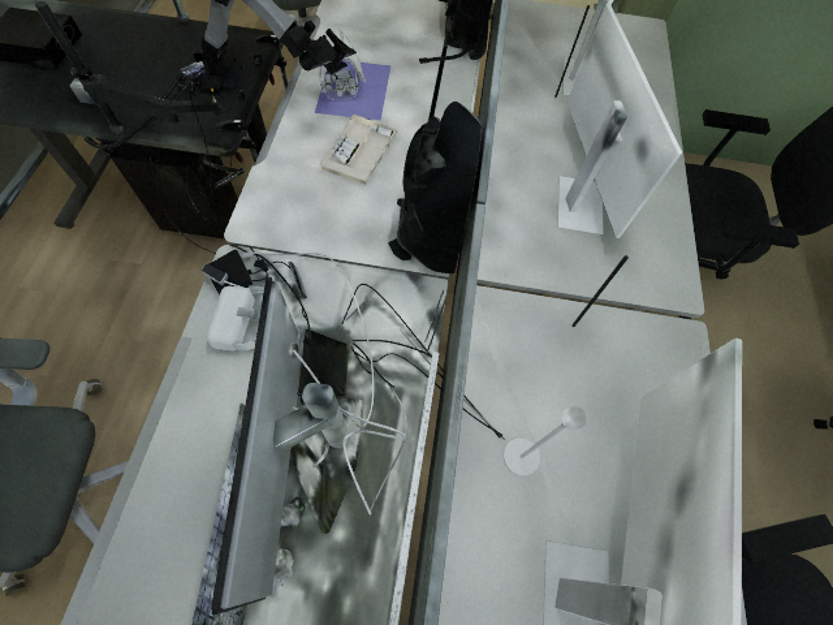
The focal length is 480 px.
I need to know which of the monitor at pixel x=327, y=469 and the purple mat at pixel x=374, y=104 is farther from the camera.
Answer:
The purple mat.
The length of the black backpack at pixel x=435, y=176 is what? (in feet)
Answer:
Approximately 1.6 feet.
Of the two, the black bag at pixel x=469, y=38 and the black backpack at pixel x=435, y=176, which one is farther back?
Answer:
The black bag.
